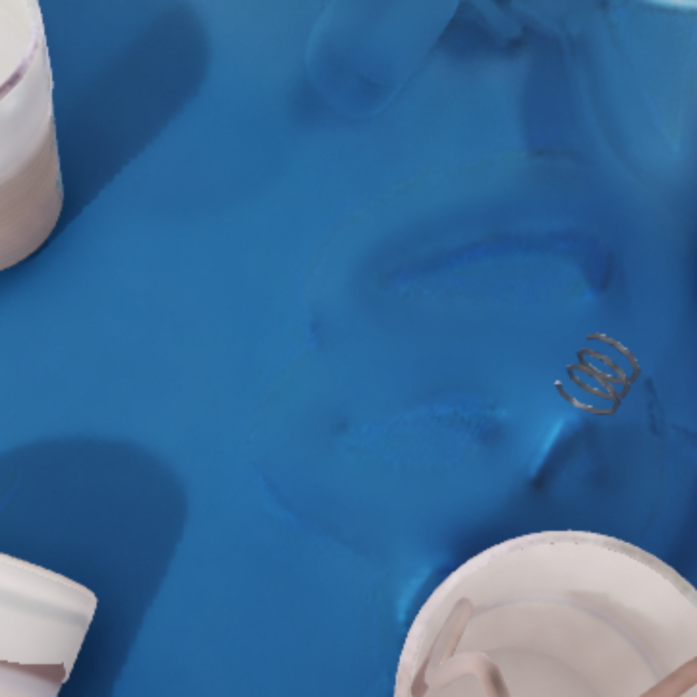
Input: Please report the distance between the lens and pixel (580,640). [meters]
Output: About 0.254 m
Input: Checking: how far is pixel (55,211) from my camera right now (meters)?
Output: About 0.326 m
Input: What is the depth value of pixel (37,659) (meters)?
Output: About 0.229 m
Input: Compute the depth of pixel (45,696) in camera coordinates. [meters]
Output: About 0.234 m
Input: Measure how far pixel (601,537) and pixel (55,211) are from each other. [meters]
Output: About 0.196 m
